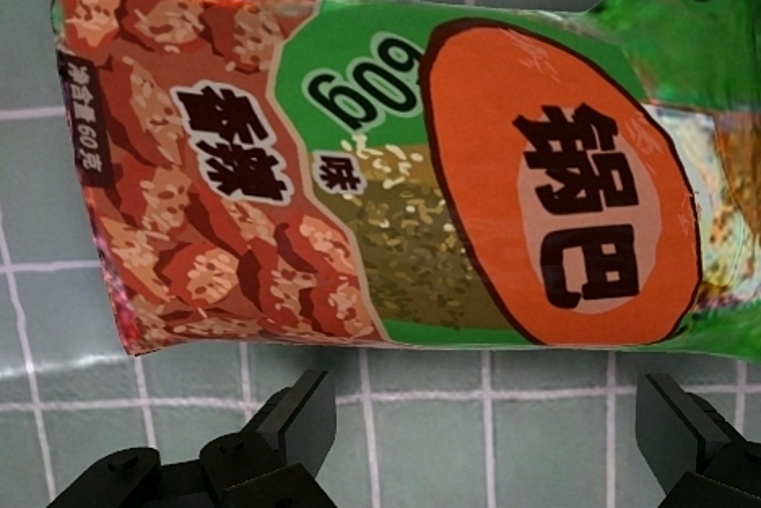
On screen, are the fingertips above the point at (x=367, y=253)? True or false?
False.
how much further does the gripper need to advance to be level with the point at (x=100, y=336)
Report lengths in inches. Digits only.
0.4
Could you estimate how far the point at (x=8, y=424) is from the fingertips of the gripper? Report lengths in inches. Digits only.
6.4
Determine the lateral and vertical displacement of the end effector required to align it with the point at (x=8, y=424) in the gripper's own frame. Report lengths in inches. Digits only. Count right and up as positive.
[-6.4, -0.8]
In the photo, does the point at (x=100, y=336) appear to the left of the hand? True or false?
True.
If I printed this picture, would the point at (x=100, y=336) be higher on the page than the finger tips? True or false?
True.
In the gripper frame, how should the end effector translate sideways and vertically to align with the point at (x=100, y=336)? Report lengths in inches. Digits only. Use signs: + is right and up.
[-4.9, 0.4]
